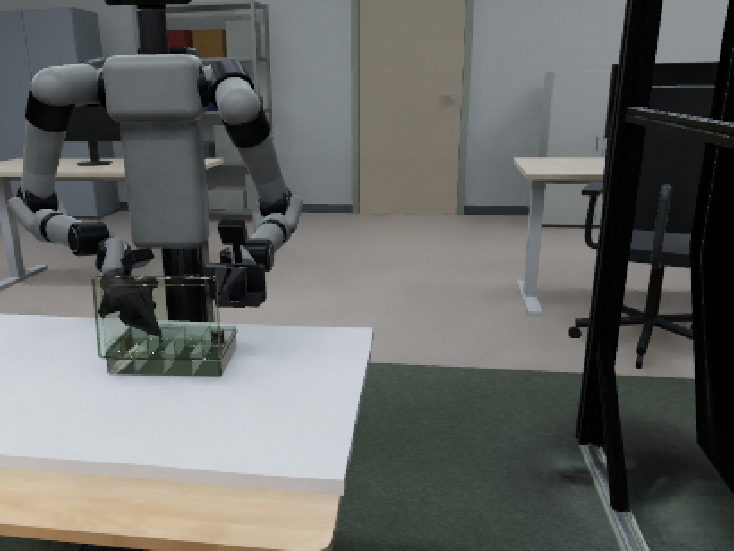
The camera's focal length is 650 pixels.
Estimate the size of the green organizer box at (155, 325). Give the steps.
Actual span ≈ 24.6 cm
Edge pixels: (94, 325), (236, 325)
Span in pixels = 236 − 94 = 142 px
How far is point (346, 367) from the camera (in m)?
1.08
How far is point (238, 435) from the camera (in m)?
0.88
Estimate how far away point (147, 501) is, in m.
0.78
